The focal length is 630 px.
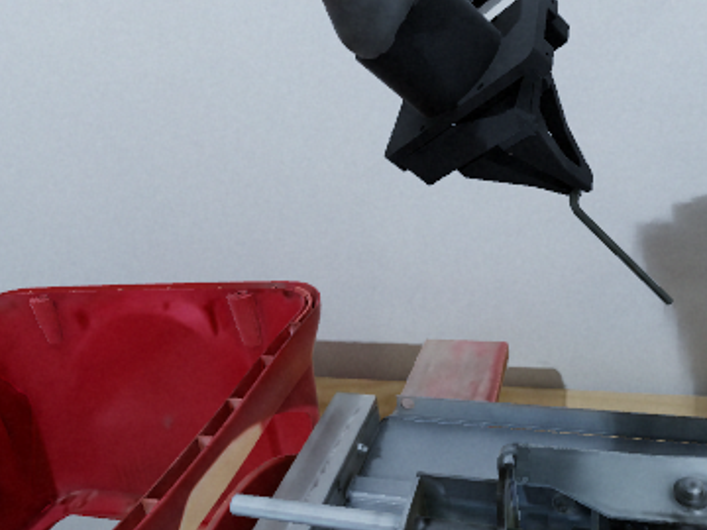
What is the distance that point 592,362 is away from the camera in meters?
0.837

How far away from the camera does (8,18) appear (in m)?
0.927

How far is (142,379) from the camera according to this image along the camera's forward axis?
79.5 cm

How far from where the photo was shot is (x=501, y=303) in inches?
33.32

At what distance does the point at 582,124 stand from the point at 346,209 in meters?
0.335

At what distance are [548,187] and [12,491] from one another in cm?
78.6

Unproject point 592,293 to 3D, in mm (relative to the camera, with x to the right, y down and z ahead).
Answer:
(308, 36, 792)

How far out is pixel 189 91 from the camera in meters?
0.872

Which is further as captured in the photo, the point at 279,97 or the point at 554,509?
the point at 279,97

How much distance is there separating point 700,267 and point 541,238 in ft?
0.626

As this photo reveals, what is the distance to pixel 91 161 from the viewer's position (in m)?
0.993

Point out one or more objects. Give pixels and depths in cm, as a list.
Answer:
- hex key (582,214): 32.3 cm

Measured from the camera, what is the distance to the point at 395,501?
55.1 centimetres

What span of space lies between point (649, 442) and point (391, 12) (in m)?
0.467

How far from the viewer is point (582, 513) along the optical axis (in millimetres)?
269

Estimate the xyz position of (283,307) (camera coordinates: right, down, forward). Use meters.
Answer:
(-0.070, 0.041, 0.671)

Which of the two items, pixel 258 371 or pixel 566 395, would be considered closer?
pixel 258 371

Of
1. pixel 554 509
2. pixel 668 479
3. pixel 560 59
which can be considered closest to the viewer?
pixel 668 479
